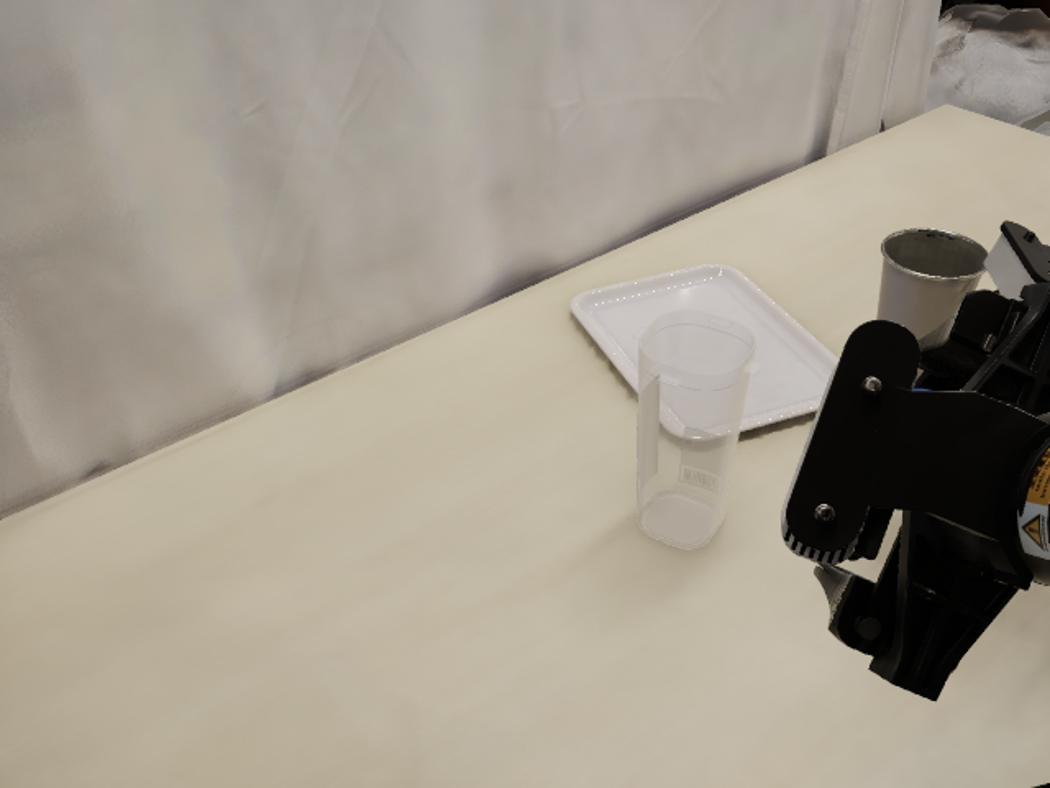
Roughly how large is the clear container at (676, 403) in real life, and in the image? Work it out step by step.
Physical span ≈ 17.5 cm
Edges: (696, 310), (702, 544)
Span in pixels = √((702 - 696)² + (544 - 310)²) = 234 px
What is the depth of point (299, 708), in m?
0.656
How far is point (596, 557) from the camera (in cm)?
75.7
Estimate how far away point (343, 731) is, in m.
0.642
